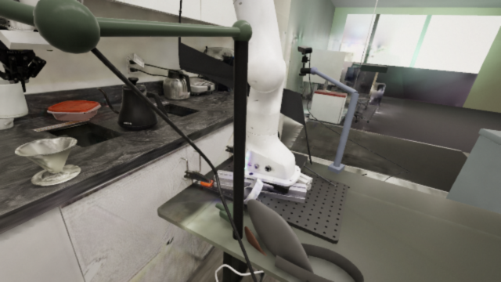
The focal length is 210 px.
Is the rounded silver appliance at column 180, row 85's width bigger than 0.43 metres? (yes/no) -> No.
